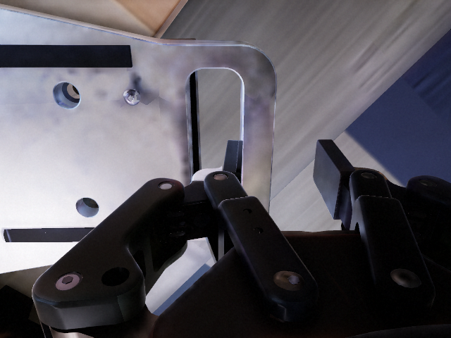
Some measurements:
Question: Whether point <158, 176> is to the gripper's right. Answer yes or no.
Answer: No.

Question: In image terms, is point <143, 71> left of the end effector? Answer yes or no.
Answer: Yes.

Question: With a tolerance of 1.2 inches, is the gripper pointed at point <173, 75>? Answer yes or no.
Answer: No.

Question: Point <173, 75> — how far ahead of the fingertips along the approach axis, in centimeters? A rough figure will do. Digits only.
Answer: 4

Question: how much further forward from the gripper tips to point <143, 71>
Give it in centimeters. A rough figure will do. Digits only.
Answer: 4

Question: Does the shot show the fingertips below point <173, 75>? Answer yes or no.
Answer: Yes.

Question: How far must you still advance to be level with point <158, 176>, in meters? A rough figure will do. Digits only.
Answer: 0.03

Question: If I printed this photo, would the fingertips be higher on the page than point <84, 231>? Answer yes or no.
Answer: Yes.

